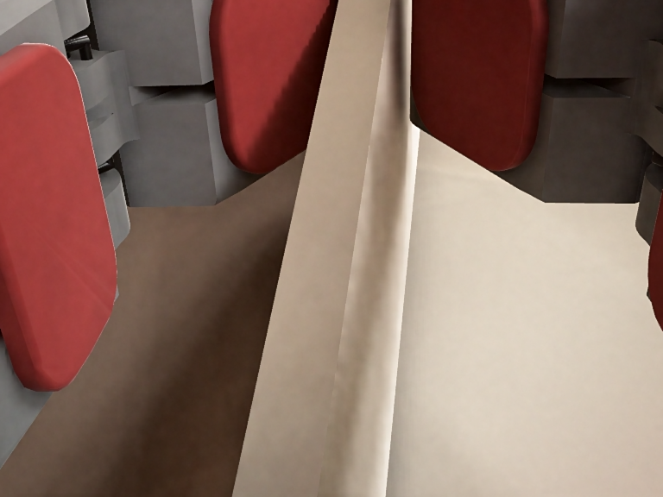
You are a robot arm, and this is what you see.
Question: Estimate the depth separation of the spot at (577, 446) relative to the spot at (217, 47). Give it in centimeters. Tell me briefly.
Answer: By about 3.6 centimeters.

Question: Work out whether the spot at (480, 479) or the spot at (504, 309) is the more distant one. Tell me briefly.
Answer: Farther: the spot at (504, 309)

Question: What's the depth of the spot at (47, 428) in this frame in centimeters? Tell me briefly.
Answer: 12.5 centimeters from the camera.

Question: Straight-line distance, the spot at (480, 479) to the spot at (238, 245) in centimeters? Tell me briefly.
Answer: Looks like 6.2 centimeters.

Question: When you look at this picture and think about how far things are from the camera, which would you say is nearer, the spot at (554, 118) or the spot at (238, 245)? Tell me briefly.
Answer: Should be the spot at (554, 118).

